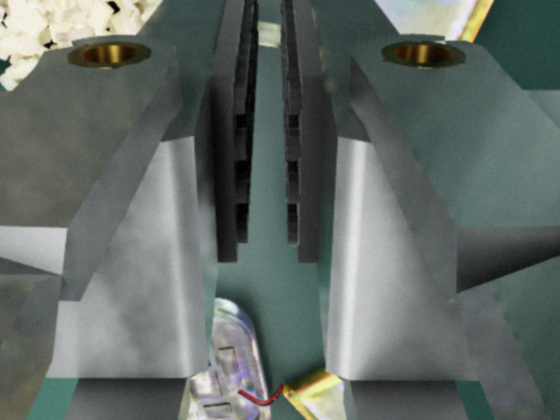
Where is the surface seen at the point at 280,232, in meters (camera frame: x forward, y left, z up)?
(0.182, 0.000, -0.006)

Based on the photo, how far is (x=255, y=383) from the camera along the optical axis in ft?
0.644

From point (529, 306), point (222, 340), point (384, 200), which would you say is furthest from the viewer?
point (222, 340)

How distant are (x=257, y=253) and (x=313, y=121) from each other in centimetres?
12.3

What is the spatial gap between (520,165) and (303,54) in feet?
0.120

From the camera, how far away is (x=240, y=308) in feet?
0.619

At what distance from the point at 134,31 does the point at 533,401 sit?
13.7cm

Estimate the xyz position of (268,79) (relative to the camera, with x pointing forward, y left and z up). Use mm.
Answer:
(161, 3, 30)

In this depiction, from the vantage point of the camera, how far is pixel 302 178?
0.221ft

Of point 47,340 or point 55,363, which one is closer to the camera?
point 47,340

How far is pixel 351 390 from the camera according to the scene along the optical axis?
60mm

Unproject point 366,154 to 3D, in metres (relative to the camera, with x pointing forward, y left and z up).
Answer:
(0.049, -0.006, 0.004)

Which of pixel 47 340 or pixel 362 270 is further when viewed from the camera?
pixel 362 270

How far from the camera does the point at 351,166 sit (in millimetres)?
50

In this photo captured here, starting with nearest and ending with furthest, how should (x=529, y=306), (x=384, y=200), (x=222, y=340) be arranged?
(x=529, y=306)
(x=384, y=200)
(x=222, y=340)

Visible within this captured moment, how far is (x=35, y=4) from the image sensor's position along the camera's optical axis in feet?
0.473

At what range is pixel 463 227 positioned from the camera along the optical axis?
0.031 meters

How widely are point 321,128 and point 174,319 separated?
0.072 ft

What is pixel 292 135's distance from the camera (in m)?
0.067

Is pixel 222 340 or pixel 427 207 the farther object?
pixel 222 340

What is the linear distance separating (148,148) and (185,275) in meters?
0.014

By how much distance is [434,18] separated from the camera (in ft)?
0.489

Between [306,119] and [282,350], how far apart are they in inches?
5.77
